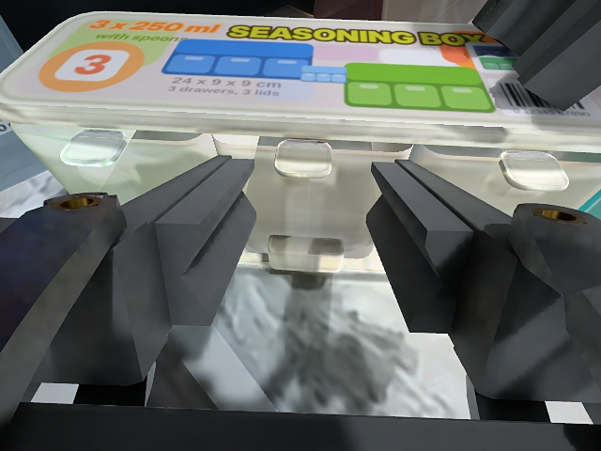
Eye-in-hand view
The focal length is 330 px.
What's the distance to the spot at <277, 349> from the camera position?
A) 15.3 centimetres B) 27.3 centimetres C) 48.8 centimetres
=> A
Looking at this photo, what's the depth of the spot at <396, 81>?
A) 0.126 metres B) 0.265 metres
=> A
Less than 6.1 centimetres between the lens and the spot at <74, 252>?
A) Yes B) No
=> A
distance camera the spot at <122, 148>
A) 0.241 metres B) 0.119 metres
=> B
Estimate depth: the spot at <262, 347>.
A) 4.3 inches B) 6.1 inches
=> B
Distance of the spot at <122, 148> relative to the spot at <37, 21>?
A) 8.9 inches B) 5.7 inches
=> A
